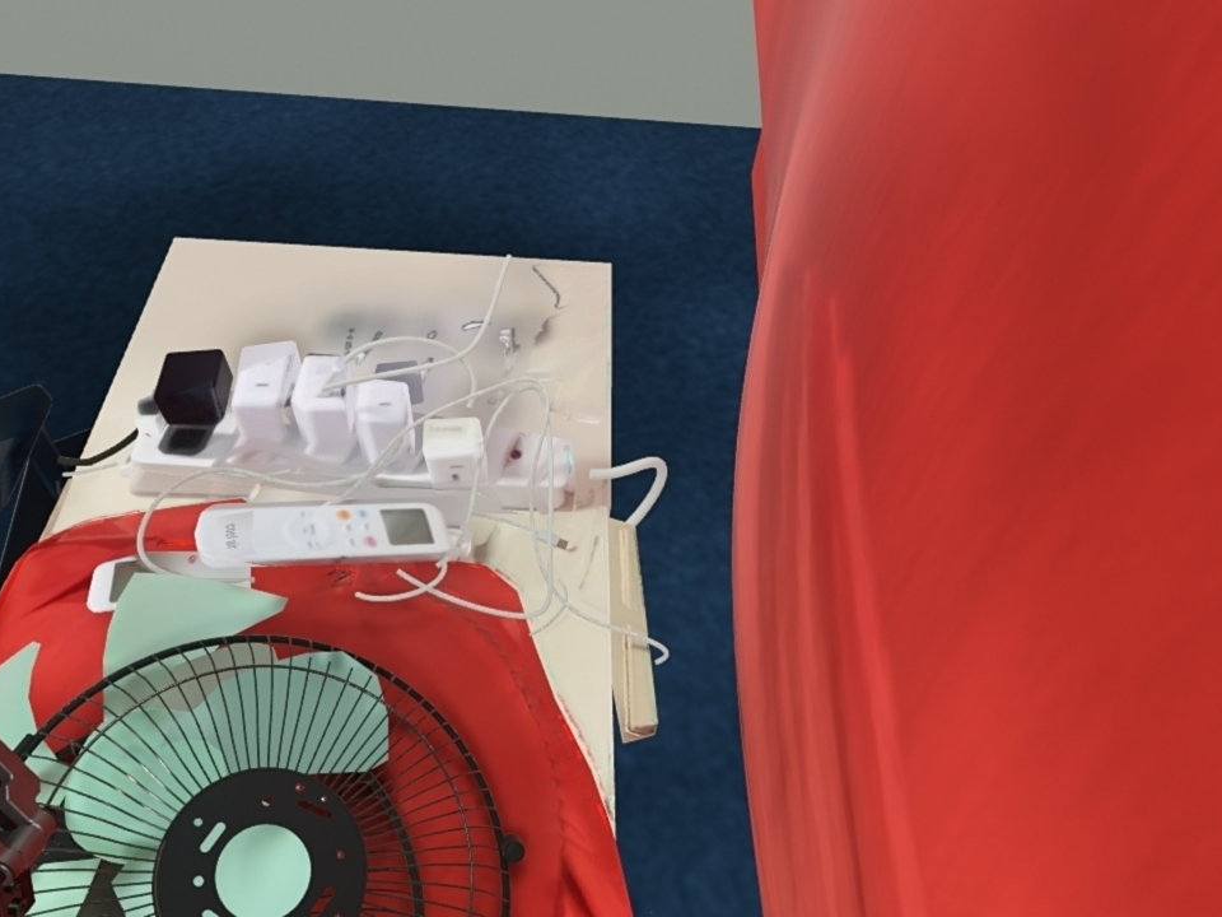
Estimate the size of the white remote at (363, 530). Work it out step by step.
Physical span ~ 17.4 cm
Edges: (195, 535), (470, 527)
Span in the image = sqrt((470 - 195)**2 + (535 - 527)**2) = 275 px
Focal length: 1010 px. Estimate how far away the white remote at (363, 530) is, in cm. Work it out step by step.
Depth = focal length * physical span / span in the image = 1010 * 17.4 / 275 = 63.9 cm
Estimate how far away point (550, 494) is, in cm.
65.2
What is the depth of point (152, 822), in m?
0.491
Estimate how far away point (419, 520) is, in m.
0.653
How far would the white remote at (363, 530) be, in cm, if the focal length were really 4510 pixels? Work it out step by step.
Depth = focal length * physical span / span in the image = 4510 * 17.4 / 275 = 285.4 cm
